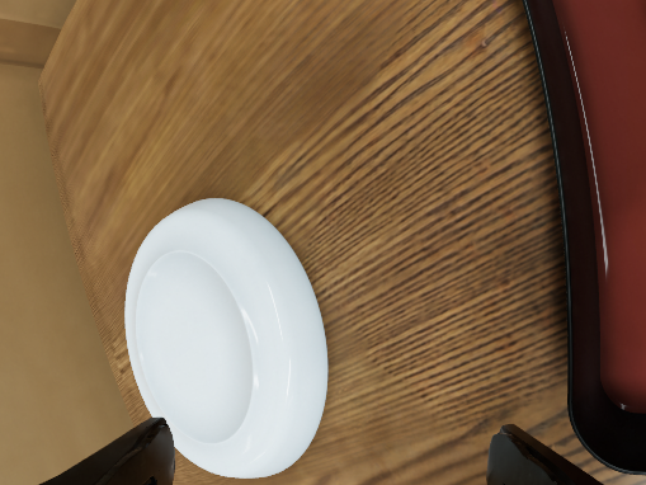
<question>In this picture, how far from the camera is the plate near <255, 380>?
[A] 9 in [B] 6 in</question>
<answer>A</answer>
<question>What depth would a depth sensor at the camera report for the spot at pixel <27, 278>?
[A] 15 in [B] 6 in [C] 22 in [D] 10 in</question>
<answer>A</answer>
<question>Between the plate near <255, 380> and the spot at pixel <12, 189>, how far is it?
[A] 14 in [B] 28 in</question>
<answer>A</answer>
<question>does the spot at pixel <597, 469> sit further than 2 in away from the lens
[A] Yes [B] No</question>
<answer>A</answer>
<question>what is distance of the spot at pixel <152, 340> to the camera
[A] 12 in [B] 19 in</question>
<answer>A</answer>
